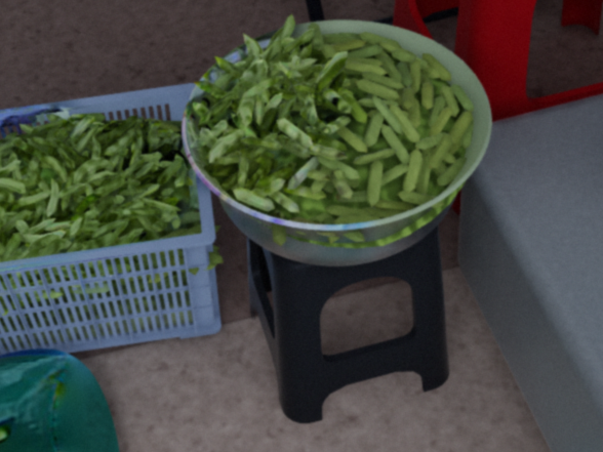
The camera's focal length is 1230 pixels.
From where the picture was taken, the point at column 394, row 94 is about one hundred twenty-five centimetres away.
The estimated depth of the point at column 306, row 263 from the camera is one hundred twenty-seven centimetres.
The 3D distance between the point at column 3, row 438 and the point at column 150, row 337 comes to twenty-three centimetres.
